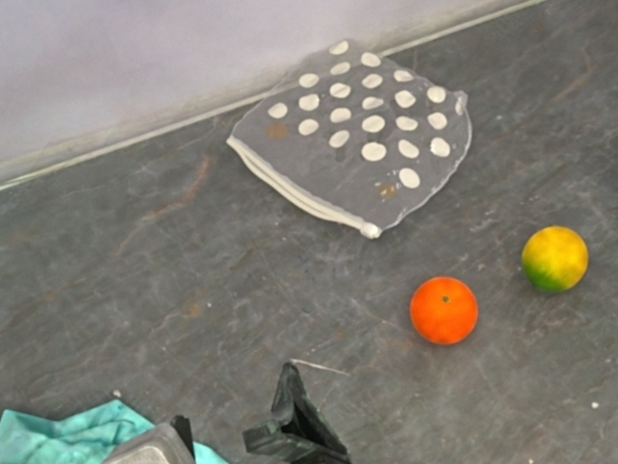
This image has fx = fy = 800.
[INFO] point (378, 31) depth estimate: 1171 millimeters.
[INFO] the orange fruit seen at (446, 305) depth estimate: 889 millimeters.
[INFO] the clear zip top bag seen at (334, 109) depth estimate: 1079 millimeters.
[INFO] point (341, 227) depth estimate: 1021 millimeters.
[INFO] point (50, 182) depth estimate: 1085 millimeters.
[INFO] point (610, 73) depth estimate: 1107 millimeters.
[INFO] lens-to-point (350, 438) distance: 894 millimeters.
